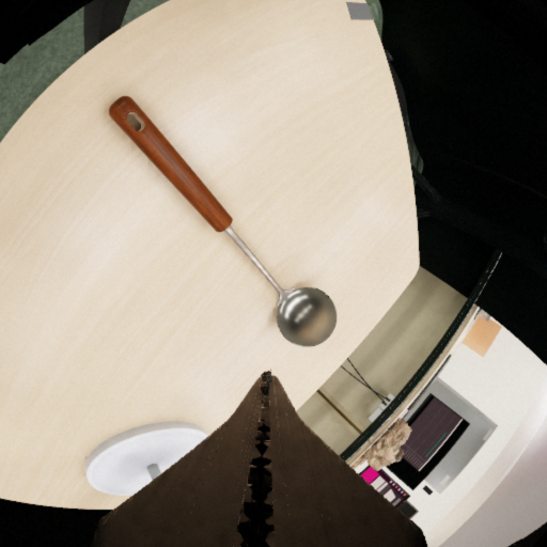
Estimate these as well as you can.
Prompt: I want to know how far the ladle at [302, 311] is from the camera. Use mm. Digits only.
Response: 330

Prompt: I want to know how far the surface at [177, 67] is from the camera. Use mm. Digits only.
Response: 143

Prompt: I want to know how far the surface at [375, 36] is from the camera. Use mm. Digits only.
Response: 209

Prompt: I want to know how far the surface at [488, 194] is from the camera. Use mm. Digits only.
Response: 1152

